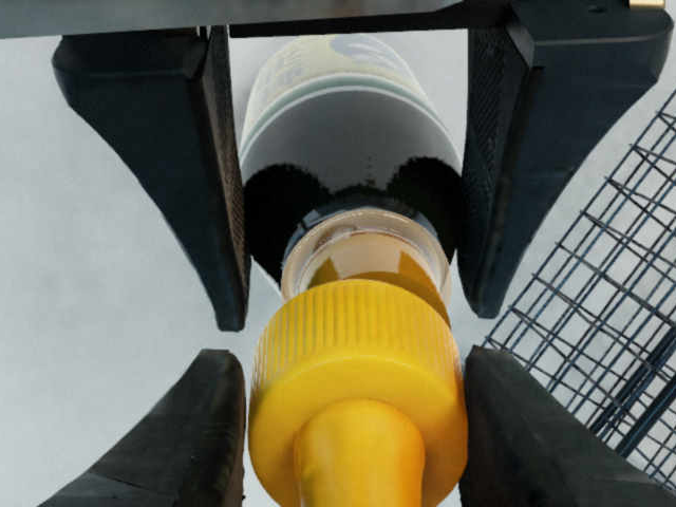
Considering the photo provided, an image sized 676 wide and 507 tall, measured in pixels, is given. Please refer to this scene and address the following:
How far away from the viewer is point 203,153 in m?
0.147

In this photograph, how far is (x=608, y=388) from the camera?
0.367 meters

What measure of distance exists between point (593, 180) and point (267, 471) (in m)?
0.245

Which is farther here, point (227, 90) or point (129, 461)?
point (227, 90)

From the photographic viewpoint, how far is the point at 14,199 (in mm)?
267

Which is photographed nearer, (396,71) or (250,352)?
(396,71)

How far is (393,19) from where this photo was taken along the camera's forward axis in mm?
147

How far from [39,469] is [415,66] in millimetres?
195

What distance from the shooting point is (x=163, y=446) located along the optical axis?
9.0cm

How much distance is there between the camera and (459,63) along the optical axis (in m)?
0.294

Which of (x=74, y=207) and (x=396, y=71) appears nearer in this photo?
(x=396, y=71)

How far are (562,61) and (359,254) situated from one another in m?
0.044

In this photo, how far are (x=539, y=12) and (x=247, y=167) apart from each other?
0.247 ft

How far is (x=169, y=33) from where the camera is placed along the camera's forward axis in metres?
0.139

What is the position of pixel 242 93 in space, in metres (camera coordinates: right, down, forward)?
(-0.031, -0.052, 0.276)

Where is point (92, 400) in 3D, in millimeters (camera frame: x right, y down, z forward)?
(-87, 52, 300)

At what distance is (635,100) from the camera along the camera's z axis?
14.3cm
